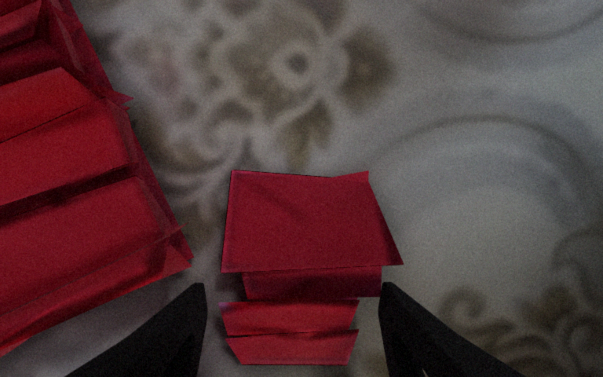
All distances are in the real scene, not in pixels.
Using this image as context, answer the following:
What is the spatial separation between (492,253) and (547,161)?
0.138ft

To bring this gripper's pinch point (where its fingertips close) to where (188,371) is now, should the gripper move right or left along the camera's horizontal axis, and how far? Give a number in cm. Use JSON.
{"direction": "left", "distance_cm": 2.9}

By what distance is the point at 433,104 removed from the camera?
124 millimetres

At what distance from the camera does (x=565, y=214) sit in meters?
0.130

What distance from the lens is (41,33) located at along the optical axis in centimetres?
9.5

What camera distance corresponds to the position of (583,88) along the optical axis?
125 millimetres

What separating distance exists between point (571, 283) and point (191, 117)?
0.167m

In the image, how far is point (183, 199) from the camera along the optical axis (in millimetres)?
125

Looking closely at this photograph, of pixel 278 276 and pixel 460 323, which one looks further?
pixel 460 323

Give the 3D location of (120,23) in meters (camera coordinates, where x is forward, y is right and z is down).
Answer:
(0.118, -0.066, -0.060)

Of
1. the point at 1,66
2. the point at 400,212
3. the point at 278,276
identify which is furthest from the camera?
the point at 400,212

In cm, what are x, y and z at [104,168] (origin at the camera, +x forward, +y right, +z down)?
(9.9, -6.1, -0.6)

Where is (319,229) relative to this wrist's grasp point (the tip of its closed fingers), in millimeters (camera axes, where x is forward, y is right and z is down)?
(2, 8, -22)

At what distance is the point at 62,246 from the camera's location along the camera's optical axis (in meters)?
0.097

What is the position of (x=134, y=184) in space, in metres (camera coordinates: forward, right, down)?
(0.103, -0.053, -0.001)

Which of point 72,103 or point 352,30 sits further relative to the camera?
point 352,30

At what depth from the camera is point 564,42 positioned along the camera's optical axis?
0.403 ft

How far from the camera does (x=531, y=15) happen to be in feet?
0.399

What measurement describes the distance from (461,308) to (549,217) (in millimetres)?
51

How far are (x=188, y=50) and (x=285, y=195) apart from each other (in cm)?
6.4

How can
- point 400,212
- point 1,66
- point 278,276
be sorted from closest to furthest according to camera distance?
1. point 1,66
2. point 278,276
3. point 400,212

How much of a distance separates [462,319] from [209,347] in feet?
0.344

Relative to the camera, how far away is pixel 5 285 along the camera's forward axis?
9.7cm

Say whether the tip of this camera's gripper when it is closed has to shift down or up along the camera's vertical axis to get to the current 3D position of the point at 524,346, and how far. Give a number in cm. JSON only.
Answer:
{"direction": "down", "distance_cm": 3.1}

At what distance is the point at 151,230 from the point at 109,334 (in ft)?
0.207

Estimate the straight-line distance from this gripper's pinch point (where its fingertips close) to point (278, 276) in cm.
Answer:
0.8

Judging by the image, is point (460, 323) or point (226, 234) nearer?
point (226, 234)
